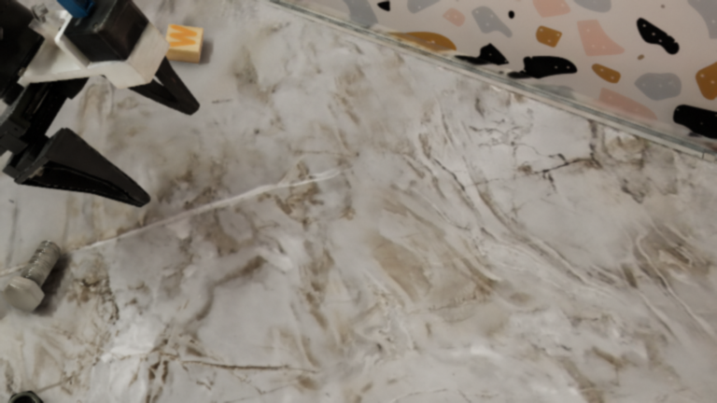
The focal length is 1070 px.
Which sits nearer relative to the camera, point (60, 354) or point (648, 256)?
point (60, 354)

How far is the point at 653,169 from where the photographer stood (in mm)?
881

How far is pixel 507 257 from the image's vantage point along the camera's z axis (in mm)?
805

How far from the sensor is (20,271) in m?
0.741

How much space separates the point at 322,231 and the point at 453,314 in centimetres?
11.5

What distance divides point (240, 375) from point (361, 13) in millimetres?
423

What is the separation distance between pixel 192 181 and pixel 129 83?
0.703ft

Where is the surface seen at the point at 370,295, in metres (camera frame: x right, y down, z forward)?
(0.008, 0.067, 0.767)

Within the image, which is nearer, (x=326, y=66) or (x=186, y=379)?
(x=186, y=379)

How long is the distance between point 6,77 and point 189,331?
21.0 centimetres

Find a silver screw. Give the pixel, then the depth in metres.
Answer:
[24,285], 0.706 metres

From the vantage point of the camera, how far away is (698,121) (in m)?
0.956

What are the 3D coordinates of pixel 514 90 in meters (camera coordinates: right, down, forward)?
(0.137, -0.097, 0.936)

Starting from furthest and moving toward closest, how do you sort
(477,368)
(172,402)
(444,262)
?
(444,262) → (477,368) → (172,402)

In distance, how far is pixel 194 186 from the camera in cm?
80.8

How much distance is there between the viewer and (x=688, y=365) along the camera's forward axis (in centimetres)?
76.6

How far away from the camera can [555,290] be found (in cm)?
79.1

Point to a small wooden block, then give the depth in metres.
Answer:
[189,47], 0.878 metres

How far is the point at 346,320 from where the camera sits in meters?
0.752
